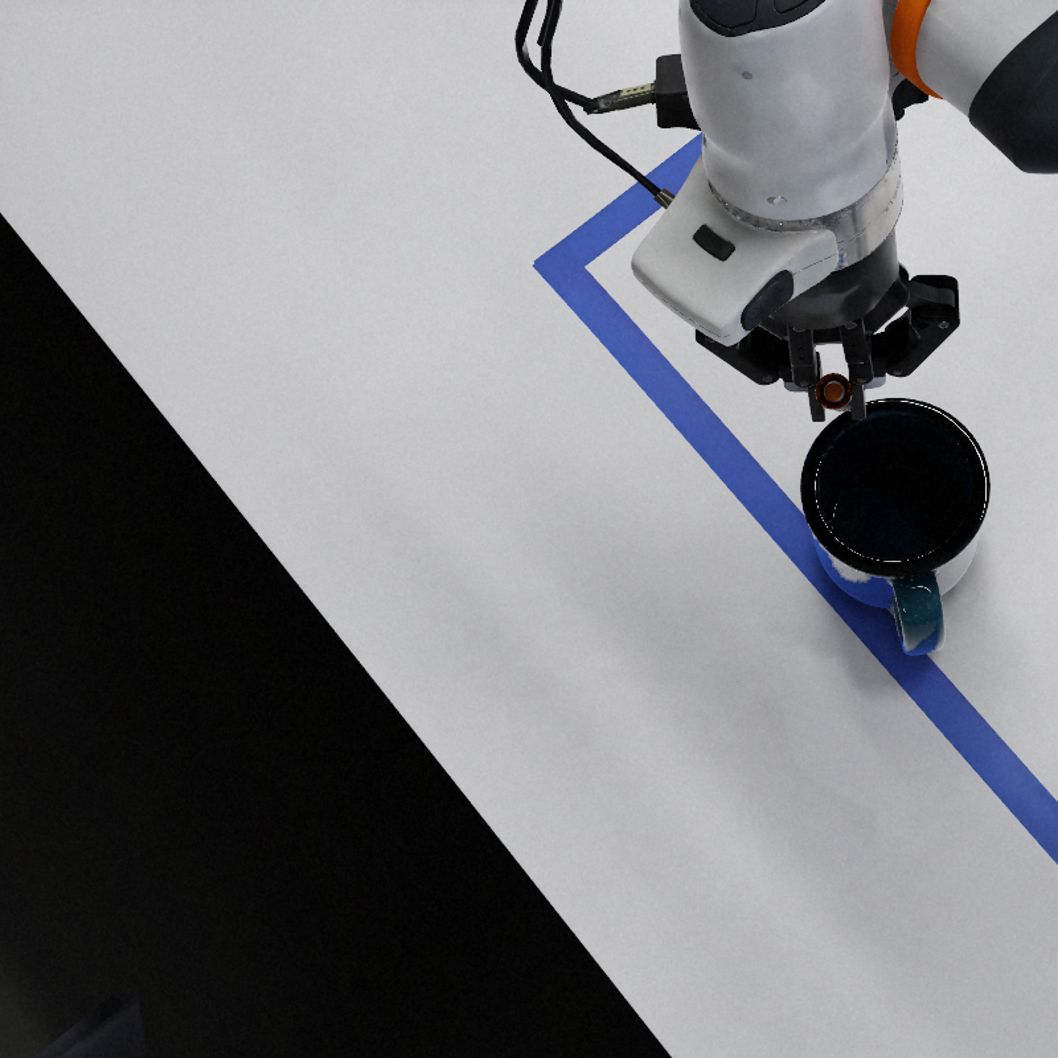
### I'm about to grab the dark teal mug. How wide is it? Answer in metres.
Side to side, the width of the dark teal mug is about 0.11 m.

